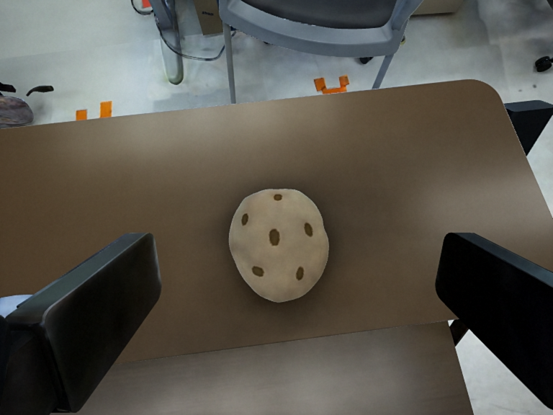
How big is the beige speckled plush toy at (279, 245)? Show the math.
True span ≈ 5.2 cm
Opposite edges: (261, 190), (297, 298)
Apparent span = sqrt((297 - 261)^2 + (298 - 190)^2) = 114 px
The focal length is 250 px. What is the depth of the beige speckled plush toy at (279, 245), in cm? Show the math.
Depth = focal length * true span / apparent span = 250 * 5.2 / 114 = 11.4 cm
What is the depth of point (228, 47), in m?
0.80
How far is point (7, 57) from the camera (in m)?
1.21
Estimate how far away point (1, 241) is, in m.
0.15
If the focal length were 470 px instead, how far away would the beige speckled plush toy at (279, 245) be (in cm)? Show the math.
Depth = focal length * true span / apparent span = 470 * 5.2 / 114 = 21.4 cm
